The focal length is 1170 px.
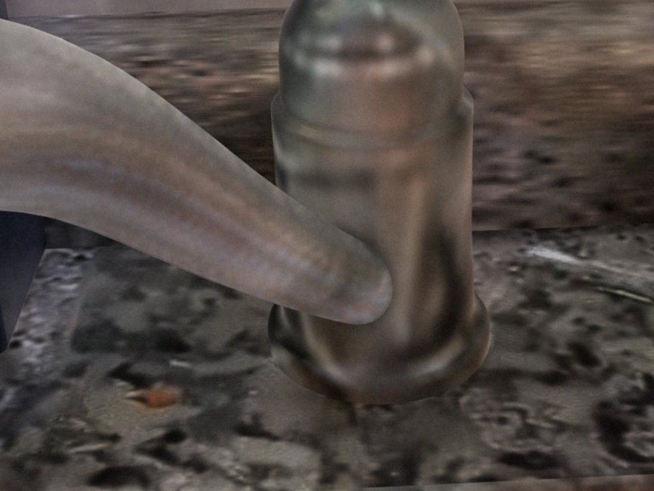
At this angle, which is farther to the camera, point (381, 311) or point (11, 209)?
point (381, 311)

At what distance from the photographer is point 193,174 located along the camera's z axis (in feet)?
0.505

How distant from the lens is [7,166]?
113 mm

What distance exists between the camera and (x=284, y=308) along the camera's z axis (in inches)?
11.53

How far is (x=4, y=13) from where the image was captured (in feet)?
0.997

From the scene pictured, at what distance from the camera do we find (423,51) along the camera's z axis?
0.809ft

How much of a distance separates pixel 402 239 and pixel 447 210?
1.3 centimetres

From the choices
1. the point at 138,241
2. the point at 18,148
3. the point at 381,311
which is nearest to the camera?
the point at 18,148

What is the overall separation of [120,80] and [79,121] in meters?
0.014

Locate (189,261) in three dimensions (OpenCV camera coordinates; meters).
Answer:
(-0.021, 0.002, 0.175)

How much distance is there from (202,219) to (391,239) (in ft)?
0.345

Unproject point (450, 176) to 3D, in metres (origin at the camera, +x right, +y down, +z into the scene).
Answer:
(0.028, -0.016, 0.262)

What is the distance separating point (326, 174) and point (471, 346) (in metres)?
0.062

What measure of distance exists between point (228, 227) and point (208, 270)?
14mm

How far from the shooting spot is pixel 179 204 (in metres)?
0.154

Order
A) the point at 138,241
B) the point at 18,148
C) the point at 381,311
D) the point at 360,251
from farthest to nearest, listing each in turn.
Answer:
1. the point at 381,311
2. the point at 360,251
3. the point at 138,241
4. the point at 18,148

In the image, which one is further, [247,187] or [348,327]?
[348,327]

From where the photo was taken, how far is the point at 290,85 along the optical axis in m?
0.257

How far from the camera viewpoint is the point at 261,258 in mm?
189

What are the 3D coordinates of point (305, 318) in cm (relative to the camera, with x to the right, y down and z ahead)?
(-0.5, 1.8, 28.2)

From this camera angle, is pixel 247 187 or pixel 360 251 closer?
pixel 247 187

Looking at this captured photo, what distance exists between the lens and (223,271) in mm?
185

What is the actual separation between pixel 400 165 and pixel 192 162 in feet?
0.348
